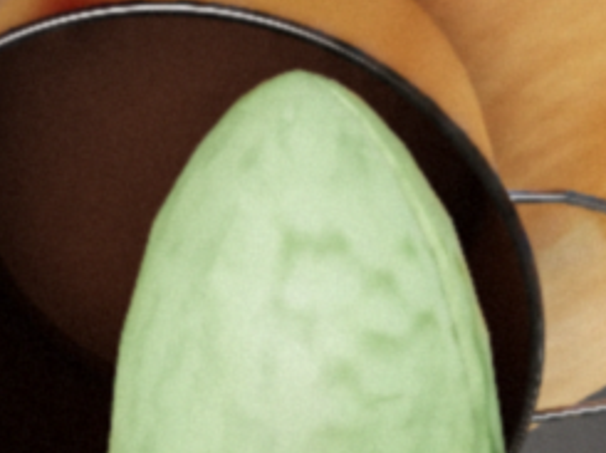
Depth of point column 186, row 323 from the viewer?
13.7 centimeters
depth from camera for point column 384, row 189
13.8 centimeters
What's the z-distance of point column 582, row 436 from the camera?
114.8 centimeters
